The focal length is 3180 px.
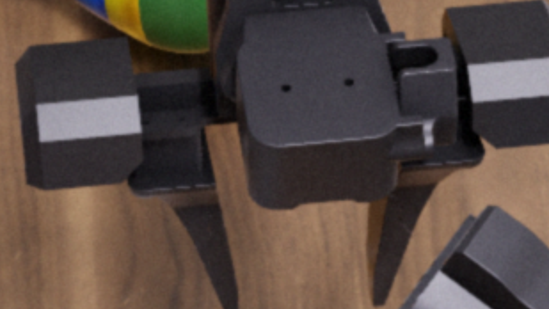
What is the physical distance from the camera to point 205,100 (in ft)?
3.49

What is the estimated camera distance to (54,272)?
1.29 meters

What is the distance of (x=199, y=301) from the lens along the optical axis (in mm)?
1276

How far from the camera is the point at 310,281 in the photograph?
1282 millimetres

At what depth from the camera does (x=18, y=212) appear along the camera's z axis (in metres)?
1.31

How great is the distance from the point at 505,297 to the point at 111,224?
51.9cm

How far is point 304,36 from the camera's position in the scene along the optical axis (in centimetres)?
101.4

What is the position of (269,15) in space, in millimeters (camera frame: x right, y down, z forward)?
(-2, -45, 1020)

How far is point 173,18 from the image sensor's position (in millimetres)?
1338

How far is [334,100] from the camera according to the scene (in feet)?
3.27

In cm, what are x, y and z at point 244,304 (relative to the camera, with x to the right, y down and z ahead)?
(-1.2, 6.0, 127.4)

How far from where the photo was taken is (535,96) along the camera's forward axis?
104.8 cm

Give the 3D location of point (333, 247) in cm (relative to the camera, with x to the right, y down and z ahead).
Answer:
(2.4, 3.8, 129.4)

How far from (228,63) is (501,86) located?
0.09m
